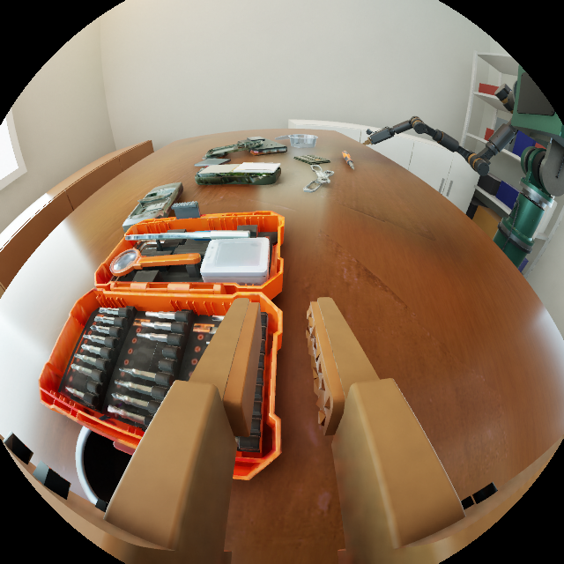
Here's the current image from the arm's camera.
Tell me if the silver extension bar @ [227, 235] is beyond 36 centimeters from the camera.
No
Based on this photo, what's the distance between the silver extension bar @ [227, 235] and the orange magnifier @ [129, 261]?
7.8 centimeters
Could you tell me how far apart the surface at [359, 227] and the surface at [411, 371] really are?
14.0 centimeters
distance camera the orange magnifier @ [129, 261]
13.7 centimeters
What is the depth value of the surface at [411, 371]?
10.0 centimeters
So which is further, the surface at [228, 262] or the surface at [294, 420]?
The surface at [228, 262]
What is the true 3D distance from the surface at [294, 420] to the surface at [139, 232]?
20.3 centimeters
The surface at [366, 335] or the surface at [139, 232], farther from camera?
The surface at [139, 232]
